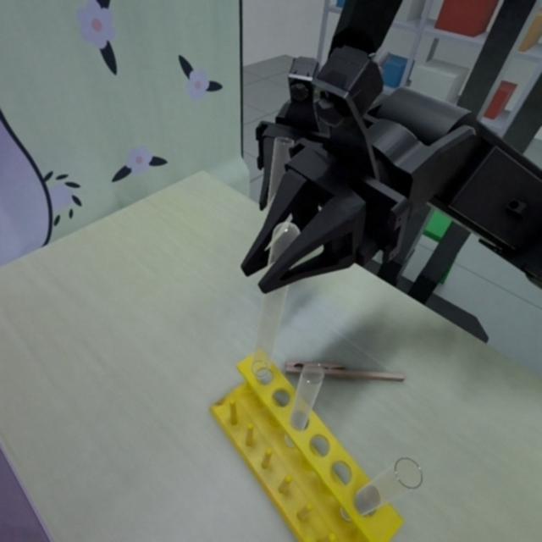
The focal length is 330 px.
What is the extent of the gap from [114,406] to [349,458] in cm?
31.9

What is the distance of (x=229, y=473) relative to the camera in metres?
0.41

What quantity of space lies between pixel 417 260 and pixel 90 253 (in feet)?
5.14

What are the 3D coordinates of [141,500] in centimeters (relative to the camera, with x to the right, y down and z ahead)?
(-15.3, 27.0, 38.8)

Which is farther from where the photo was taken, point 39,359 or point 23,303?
point 23,303

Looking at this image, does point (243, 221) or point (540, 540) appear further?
point (243, 221)

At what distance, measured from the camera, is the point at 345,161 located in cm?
23.1

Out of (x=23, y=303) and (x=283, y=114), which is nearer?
(x=283, y=114)

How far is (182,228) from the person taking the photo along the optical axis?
709mm

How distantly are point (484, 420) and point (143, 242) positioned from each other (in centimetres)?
66.1

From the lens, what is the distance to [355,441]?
17.50 inches

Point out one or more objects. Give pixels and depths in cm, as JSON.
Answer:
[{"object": "clear empty test tube", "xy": [273, 318], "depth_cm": 28.6}, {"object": "yellow test tube rack", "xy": [261, 445], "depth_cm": 42.0}, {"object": "wooden test tube holder", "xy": [333, 372], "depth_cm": 49.6}]

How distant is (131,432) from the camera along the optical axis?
1.431 feet

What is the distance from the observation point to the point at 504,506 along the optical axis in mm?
405

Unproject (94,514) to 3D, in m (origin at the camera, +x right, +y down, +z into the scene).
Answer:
(-0.202, 0.278, 0.377)

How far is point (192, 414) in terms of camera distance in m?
0.46

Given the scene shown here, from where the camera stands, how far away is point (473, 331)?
114.5 cm

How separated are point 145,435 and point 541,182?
1.738ft
